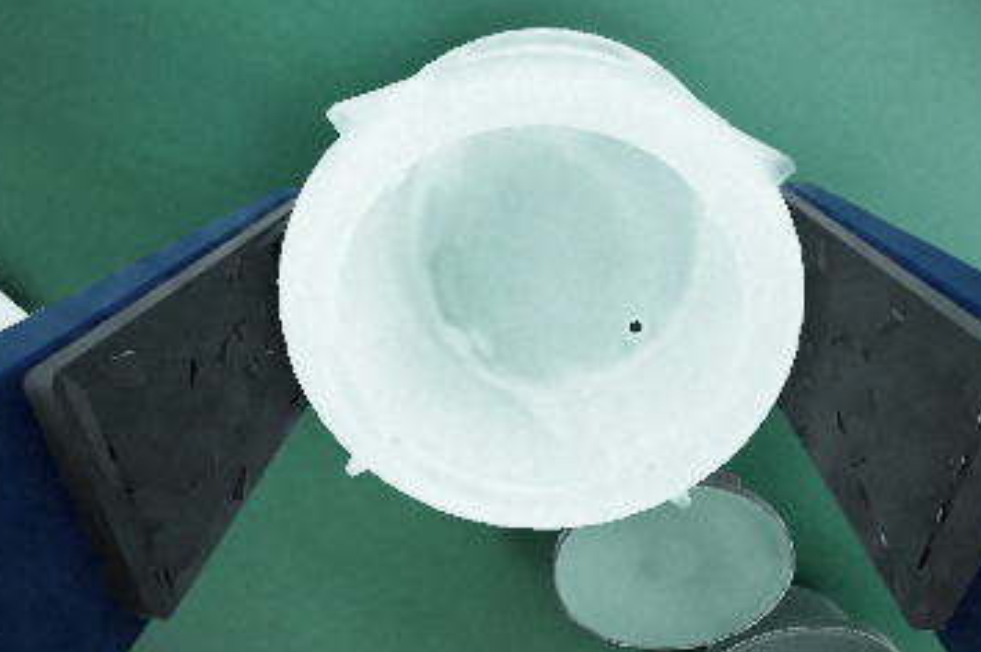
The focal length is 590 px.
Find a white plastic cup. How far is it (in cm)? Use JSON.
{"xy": [598, 285], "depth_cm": 10.2}
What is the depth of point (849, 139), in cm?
10.2
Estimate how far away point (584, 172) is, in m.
0.093
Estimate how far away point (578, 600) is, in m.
0.133
